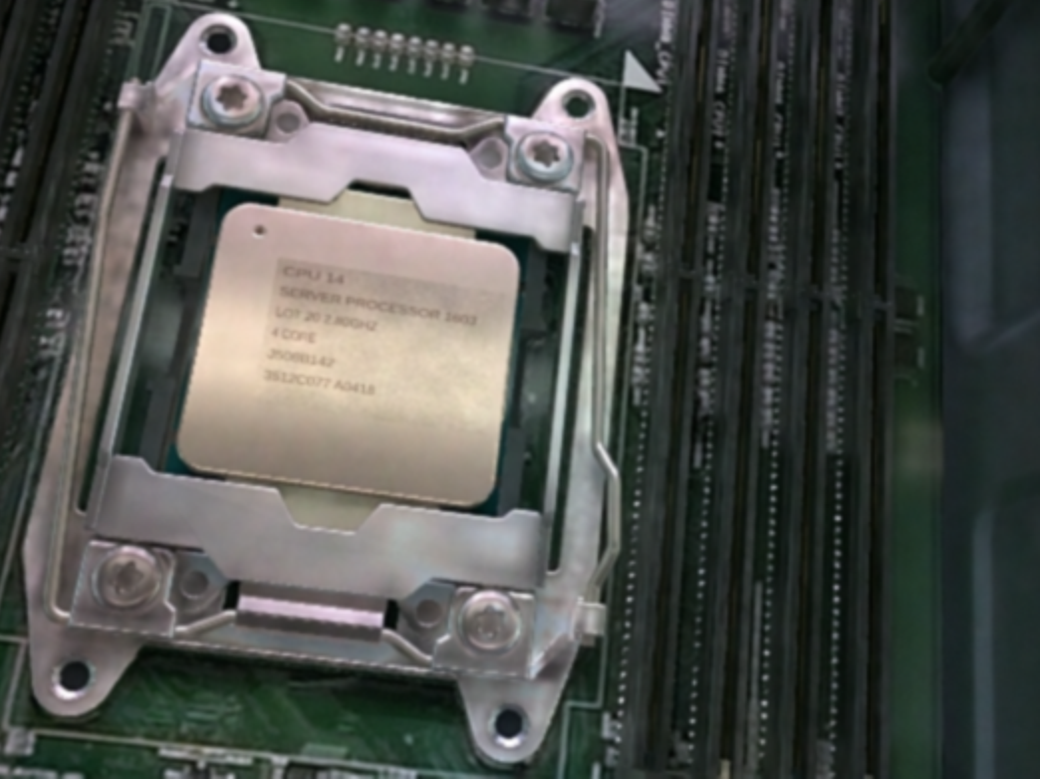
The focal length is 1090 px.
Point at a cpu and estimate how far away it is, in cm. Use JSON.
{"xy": [383, 361], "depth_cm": 15.0}
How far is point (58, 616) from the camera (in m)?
0.14
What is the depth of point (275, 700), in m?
0.14
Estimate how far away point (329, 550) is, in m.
0.14
